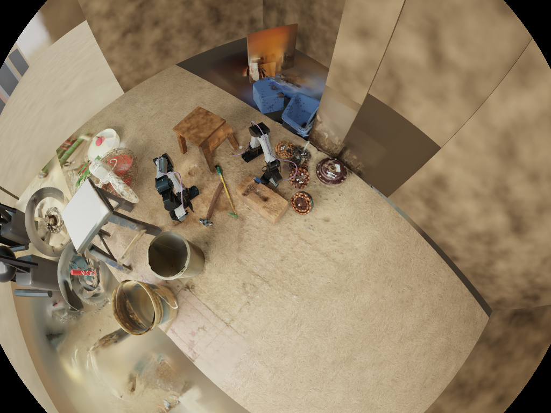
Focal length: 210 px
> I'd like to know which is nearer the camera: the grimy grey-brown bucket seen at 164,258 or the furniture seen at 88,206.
The furniture
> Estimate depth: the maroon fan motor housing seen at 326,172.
5.0 feet
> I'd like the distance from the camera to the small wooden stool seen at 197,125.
4.5 feet
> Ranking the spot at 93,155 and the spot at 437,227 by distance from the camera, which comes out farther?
The spot at 93,155
